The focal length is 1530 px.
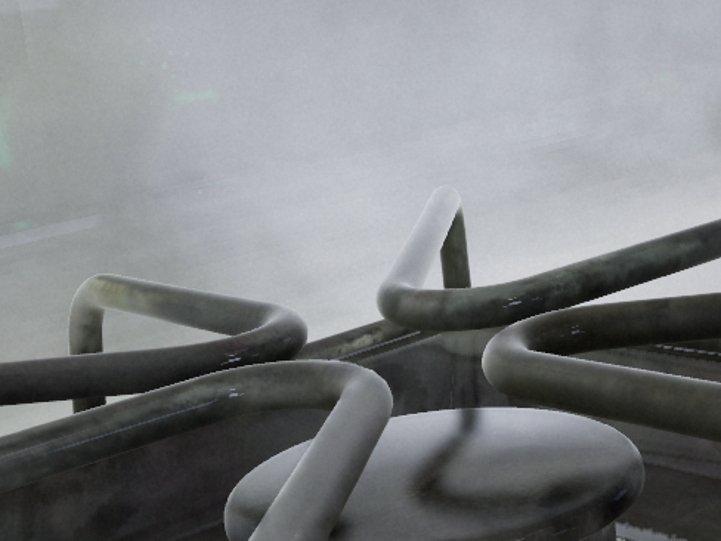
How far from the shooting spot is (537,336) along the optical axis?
0.722ft

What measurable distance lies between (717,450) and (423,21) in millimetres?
202

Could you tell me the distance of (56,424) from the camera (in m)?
0.201

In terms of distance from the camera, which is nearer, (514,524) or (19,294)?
(514,524)

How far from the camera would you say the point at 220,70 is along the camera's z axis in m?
0.425

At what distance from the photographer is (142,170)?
1.355ft

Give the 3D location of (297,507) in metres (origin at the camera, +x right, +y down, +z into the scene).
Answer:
(-0.006, 0.025, 0.158)

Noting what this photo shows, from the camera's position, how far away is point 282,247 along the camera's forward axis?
0.434 meters

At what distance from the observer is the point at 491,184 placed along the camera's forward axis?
0.483 meters

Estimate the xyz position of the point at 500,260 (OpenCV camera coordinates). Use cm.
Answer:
(4.2, -0.3, 45.5)

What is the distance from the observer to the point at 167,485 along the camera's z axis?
0.320m

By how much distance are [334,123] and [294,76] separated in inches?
0.78

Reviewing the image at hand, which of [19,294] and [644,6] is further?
[644,6]

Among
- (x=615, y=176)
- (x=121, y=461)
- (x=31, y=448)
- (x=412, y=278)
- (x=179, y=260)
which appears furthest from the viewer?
(x=615, y=176)

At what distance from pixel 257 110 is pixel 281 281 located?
0.050m

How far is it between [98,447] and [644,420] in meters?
0.072

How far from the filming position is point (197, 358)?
0.770 ft
